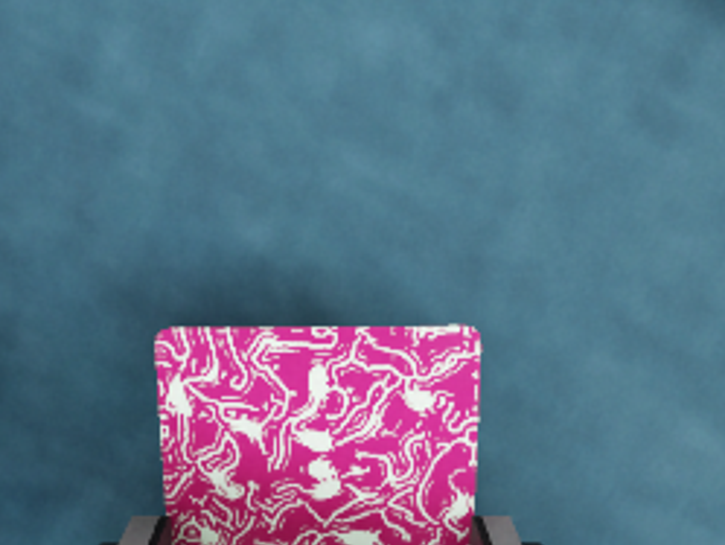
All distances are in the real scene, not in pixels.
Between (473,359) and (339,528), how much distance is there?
0.040 m

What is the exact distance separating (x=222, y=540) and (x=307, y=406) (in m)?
0.031

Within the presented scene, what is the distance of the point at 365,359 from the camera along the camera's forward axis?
0.155m

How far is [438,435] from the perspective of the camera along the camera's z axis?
15.9cm

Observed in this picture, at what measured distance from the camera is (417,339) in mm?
155

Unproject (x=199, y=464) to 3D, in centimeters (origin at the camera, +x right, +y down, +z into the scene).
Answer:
(-2.9, 3.4, 15.9)

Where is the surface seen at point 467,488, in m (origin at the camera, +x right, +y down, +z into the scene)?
(0.019, 0.039, 0.162)

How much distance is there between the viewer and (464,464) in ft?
0.527

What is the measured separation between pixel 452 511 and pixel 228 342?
51 millimetres

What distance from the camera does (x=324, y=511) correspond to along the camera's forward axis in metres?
0.161

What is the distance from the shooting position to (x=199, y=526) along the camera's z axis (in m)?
0.161

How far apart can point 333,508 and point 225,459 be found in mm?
22

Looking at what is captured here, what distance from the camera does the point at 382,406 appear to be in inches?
6.19

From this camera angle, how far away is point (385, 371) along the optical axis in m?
0.156

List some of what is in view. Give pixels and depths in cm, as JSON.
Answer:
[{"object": "pink patterned rectangle", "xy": [301, 438], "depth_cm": 15.8}]
